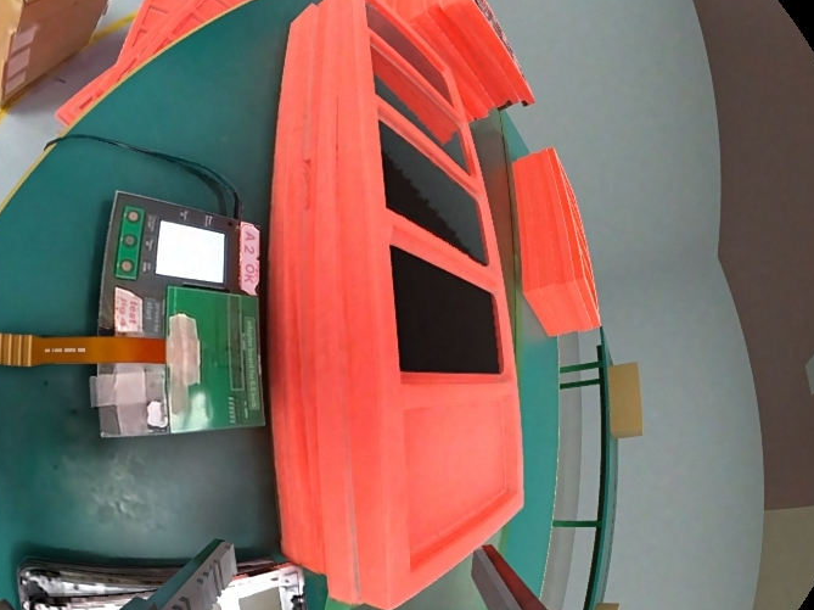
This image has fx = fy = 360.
Compared with the jaws, the point at (325,121) is off to the left.
The left/right gap between the gripper fingers and the point at (471,279) measures 93 millimetres to the right.
For the jaws to point directly at the point at (325,121), the camera frame direction is up.
Compared with the fingertips, the point at (443,503) sits off to the side by 55 millimetres to the right.
According to the wrist camera, the point at (471,279) sits relative to the claw's center line at 139 millimetres up.
The gripper's remaining advance to be level with the point at (443,503) is 124 millimetres.
Counting only the direction the gripper points, the point at (325,121) is ahead of the jaw tips by 106 millimetres.
